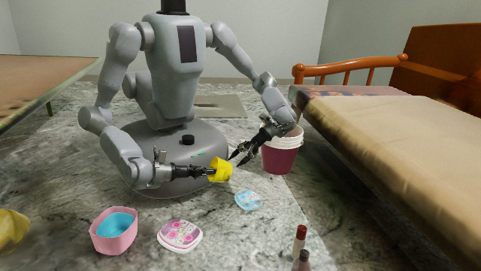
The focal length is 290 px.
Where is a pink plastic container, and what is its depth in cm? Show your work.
Pixel: (123, 243)
Opposite edges: (113, 206), (113, 255)
Apparent span = 255 − 206 = 49 px
Real span ≈ 19.6 cm
Distance = focal length × real span / apparent span = 290 × 19.6 / 49 = 116.0 cm
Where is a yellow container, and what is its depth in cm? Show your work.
Pixel: (224, 172)
Opposite edges: (215, 182), (224, 160)
Apparent span = √((224 − 215)² + (182 − 160)²) = 24 px
Real span ≈ 9.4 cm
Distance = focal length × real span / apparent span = 290 × 9.4 / 24 = 113.6 cm
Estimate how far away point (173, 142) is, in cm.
136.5
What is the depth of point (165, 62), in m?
1.164
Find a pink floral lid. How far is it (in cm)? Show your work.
Pixel: (185, 239)
Opposite edges: (167, 248), (192, 223)
Apparent span = √((192 − 167)² + (248 − 223)²) = 35 px
Real span ≈ 14.3 cm
Distance = focal length × real span / apparent span = 290 × 14.3 / 35 = 118.5 cm
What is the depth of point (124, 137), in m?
1.078
